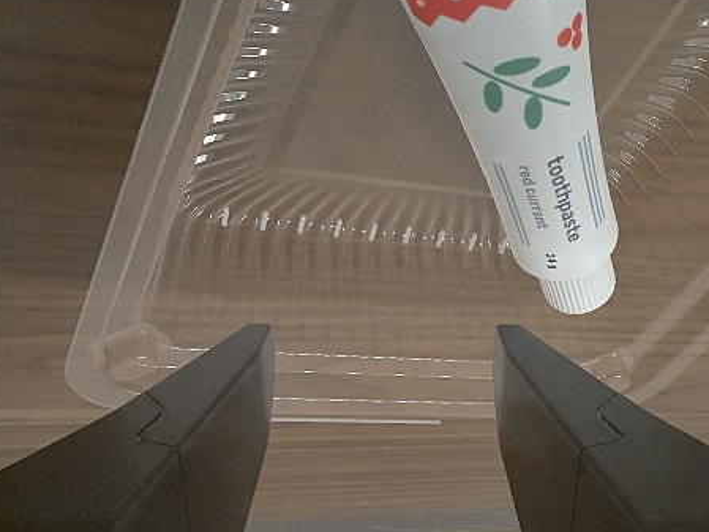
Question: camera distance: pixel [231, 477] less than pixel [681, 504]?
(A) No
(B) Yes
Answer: A

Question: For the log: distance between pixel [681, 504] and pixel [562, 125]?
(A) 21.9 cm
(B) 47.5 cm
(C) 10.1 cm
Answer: C

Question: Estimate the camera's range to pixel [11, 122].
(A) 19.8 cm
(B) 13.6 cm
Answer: A

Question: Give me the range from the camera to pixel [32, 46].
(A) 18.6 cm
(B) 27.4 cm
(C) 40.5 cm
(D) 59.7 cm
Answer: A

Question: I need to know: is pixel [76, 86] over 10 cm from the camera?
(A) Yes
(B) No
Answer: A

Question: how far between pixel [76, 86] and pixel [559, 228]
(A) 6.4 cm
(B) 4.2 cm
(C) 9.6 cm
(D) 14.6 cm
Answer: C

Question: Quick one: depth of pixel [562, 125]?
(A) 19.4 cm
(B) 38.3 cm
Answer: A

